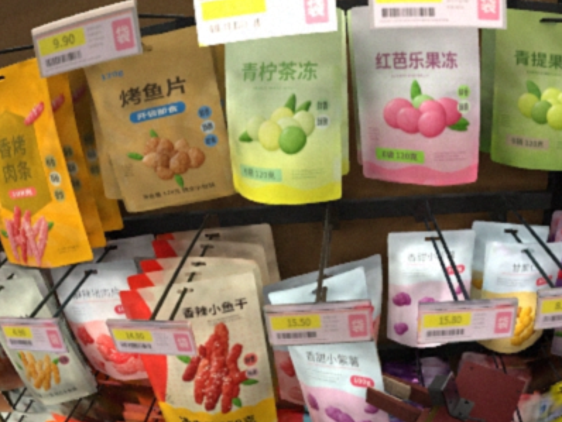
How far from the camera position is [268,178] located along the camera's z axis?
45.5 cm

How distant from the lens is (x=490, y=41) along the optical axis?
0.495 m

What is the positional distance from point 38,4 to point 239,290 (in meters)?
0.564

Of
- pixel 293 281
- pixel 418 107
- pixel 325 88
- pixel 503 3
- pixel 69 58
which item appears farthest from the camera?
pixel 293 281

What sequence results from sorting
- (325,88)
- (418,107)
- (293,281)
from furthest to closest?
(293,281), (418,107), (325,88)

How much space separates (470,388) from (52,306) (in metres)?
0.643

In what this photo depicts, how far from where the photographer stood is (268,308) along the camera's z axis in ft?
1.379

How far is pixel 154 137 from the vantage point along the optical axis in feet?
1.594

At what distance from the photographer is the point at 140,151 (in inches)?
19.42

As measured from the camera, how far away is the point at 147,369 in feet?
2.007

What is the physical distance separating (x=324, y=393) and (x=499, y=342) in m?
0.287

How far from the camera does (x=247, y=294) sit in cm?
58.1

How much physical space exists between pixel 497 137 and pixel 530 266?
0.190m

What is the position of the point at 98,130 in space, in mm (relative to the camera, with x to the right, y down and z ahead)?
(-219, -97, 501)

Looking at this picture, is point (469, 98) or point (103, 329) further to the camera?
point (103, 329)

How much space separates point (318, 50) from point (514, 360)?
2.287 ft

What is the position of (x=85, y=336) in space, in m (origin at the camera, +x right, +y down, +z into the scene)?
(-0.334, 0.203, 0.687)

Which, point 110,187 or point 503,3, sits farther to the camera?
point 110,187

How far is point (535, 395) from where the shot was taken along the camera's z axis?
0.624 meters

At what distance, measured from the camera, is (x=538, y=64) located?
0.437 metres

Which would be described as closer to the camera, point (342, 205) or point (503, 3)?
point (503, 3)

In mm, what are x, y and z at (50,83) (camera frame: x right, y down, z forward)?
(-290, -160, 497)

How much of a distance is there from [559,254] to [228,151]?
45.9cm
